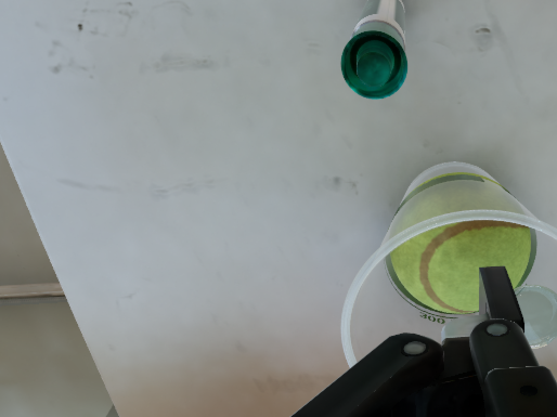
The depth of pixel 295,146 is 298 mm.
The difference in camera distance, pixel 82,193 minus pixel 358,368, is 216 mm.
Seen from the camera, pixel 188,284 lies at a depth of 342 mm.
